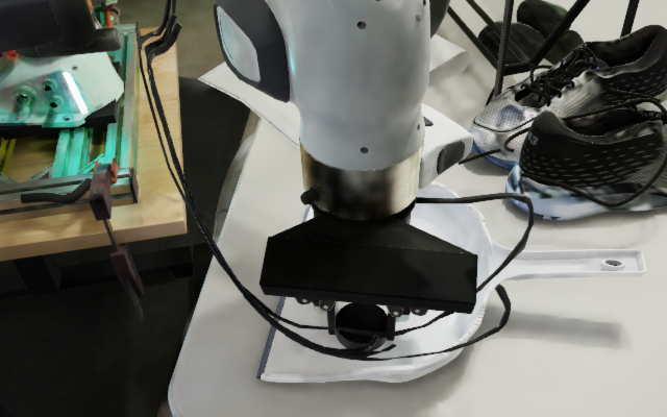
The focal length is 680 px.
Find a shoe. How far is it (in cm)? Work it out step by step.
Position in the image: (602, 151)
Endpoints: (581, 113), (593, 214)
Apparent span = √((593 - 581)² + (214 - 113)²) = 102 px
Physical span ≈ 10.8 cm
Distance = focal length · physical span / apparent span = 680 · 10.8 / 102 = 72.0 cm
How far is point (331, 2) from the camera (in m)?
0.374
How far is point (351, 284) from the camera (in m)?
0.441
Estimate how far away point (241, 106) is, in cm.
245.9
